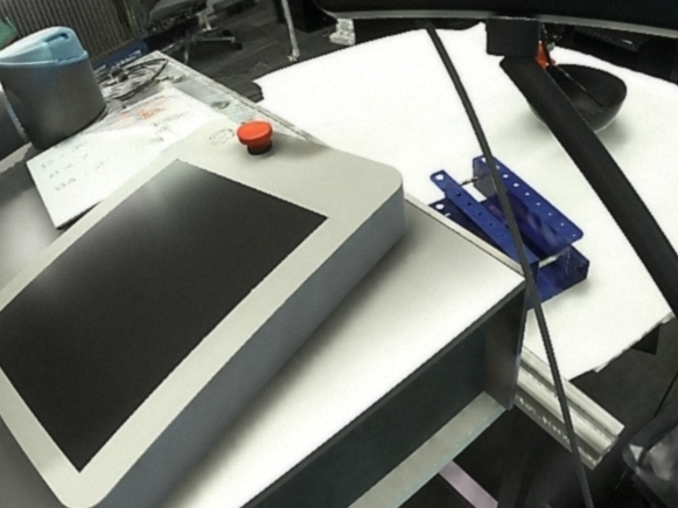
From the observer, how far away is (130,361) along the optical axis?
31.1cm

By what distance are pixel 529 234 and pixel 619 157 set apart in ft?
0.933

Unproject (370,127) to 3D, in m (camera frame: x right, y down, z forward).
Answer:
(0.051, -0.217, 0.908)

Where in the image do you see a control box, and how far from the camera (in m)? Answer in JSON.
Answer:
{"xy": [119, 301], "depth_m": 0.351}

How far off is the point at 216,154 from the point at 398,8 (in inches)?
11.45

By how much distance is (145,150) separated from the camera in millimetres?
544

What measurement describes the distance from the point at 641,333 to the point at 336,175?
0.364 metres

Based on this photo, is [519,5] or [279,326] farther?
[279,326]

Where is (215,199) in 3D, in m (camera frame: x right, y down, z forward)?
(-0.097, -0.044, 0.414)

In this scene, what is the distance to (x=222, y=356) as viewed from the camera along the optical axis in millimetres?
301

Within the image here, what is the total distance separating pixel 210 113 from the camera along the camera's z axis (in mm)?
586

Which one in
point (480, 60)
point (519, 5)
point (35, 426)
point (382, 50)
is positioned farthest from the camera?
point (382, 50)

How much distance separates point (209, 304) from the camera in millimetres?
333

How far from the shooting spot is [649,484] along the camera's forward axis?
0.477 m

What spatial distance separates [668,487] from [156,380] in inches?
20.73

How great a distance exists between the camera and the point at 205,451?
307mm

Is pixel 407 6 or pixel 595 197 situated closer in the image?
pixel 407 6

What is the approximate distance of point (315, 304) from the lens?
0.351 meters
